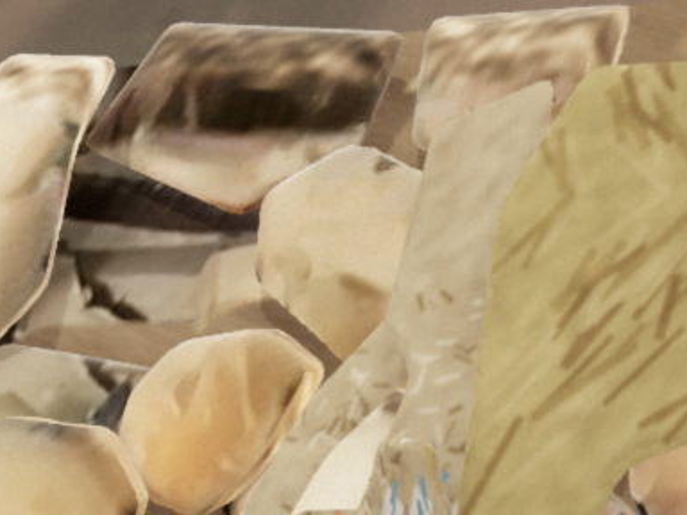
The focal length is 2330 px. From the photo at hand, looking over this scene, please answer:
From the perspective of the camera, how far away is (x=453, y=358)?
63.3 centimetres

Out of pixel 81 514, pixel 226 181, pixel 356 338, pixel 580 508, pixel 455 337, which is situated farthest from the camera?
pixel 226 181

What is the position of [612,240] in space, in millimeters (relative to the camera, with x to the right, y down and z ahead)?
(68, -4, 590)

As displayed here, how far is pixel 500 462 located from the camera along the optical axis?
580 mm

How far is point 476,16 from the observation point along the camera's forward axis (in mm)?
1552

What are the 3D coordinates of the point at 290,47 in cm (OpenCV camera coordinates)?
(-3.5, -14.1, 156.7)

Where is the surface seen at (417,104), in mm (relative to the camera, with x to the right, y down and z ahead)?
(48, -100, 1523)

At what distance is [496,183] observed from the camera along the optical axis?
653 mm

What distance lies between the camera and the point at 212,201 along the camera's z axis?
4.934 ft

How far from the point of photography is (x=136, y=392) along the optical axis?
1.32 m

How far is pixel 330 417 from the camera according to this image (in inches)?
26.24

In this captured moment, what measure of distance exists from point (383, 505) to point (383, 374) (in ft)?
0.18

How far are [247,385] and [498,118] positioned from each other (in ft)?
2.01

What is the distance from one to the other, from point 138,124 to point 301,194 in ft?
0.63

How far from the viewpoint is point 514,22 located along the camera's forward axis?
1508 millimetres

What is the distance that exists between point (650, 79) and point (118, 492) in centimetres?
67.2

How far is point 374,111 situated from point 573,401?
38.95 inches

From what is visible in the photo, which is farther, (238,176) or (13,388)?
(238,176)

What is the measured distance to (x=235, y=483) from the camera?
4.159 feet

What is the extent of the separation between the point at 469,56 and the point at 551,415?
3.081ft

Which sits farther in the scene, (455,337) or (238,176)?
(238,176)

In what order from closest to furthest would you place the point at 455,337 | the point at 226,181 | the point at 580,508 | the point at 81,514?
1. the point at 580,508
2. the point at 455,337
3. the point at 81,514
4. the point at 226,181

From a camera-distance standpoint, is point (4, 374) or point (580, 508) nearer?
point (580, 508)
